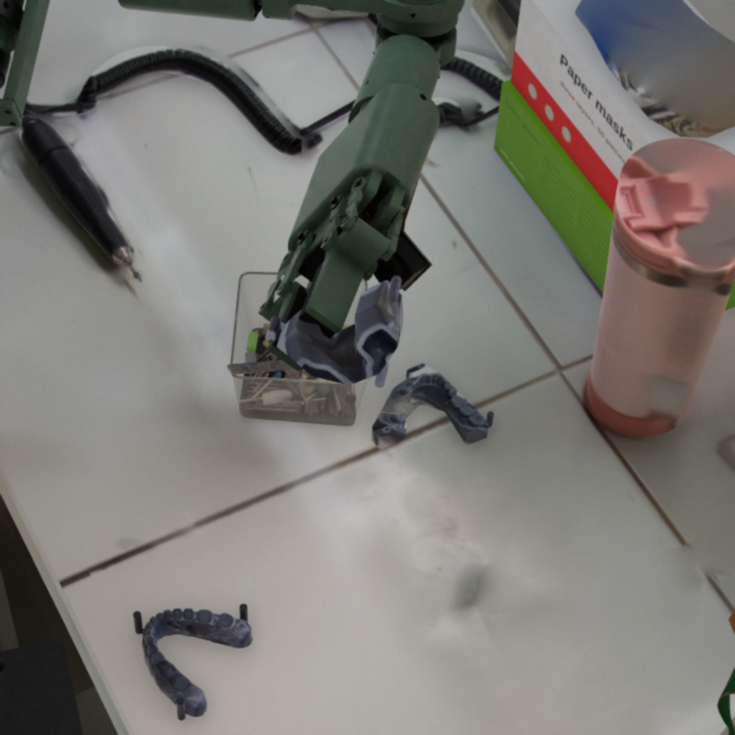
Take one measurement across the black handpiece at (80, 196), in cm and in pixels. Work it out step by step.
Real span ≈ 2.8 cm
Edge pixels: (66, 207), (95, 186)
Span in pixels = √((95 - 66)² + (207 - 186)²) = 36 px
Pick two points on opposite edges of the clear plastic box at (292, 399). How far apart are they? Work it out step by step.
Real span ≈ 8.9 cm
Edge pixels: (236, 398), (361, 402)
Span in pixels = √((361 - 236)² + (402 - 398)²) = 125 px
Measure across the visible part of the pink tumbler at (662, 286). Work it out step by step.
Real span ≈ 8.4 cm
Edge pixels: (604, 278), (729, 297)
Span in pixels = √((729 - 604)² + (297 - 278)²) = 126 px
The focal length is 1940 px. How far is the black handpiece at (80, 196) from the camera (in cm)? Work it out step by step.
Distance = focal length × real span / span in pixels = 1940 × 2.8 / 36 = 150.9 cm
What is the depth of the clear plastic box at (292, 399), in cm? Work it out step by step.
Distance = focal length × real span / span in pixels = 1940 × 8.9 / 125 = 138.1 cm
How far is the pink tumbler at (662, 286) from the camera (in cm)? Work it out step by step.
Distance = focal length × real span / span in pixels = 1940 × 8.4 / 126 = 129.3 cm
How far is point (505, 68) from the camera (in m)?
1.60
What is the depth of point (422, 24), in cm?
130.4
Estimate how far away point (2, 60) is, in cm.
130.7
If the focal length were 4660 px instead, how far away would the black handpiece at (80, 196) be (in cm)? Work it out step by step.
Distance = focal length × real span / span in pixels = 4660 × 2.8 / 36 = 362.4 cm
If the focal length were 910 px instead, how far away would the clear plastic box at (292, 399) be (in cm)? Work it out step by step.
Distance = focal length × real span / span in pixels = 910 × 8.9 / 125 = 64.8 cm
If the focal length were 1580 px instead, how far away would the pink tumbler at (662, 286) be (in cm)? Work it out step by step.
Distance = focal length × real span / span in pixels = 1580 × 8.4 / 126 = 105.3 cm
